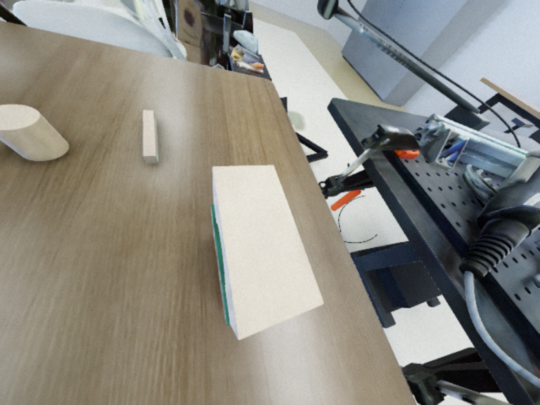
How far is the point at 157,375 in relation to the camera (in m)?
0.092

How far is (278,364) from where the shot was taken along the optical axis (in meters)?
0.109

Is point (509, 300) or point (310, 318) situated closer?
point (310, 318)

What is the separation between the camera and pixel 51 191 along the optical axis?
0.123 meters

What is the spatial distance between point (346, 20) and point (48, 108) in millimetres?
512

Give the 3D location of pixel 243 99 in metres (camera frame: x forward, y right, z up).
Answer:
(0.262, -0.044, 0.171)

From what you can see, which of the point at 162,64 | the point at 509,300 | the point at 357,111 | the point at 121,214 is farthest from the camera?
the point at 357,111

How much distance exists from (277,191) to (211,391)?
126 millimetres

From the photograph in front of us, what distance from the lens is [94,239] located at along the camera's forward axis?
4.54 inches

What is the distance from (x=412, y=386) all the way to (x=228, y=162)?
1.030 ft

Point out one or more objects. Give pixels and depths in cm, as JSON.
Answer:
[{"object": "wooden brick", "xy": [149, 119], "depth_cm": 17.1}]

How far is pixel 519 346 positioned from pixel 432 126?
28.3 cm

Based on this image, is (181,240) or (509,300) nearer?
(181,240)

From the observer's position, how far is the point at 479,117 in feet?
1.366

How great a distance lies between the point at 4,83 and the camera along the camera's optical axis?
0.517 feet

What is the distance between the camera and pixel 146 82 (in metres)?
0.217

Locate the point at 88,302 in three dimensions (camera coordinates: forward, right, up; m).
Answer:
(0.099, -0.113, -0.062)

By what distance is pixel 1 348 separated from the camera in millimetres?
82
